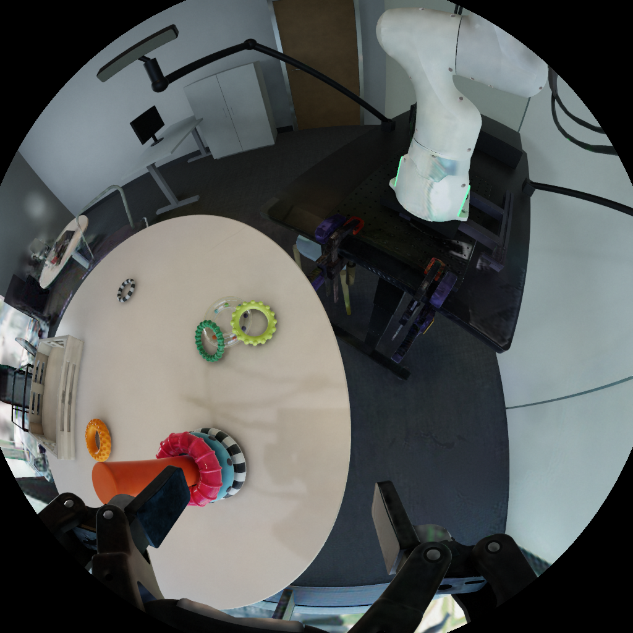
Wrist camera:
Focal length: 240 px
1. How far off is the dark green ring at (221,348) from the whitish crate at (59,364) in cm? No need to be exact. Answer in JSON.
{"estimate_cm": 60}
2. Which is farther away in this picture, the whitish crate at (59,364) or the dark green ring at (221,348)? Answer in JSON.
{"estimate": "whitish crate"}
3. Say which is more distant from the camera: the red ring at (193,448) or the chair at (117,239). Answer in JSON.
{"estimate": "chair"}
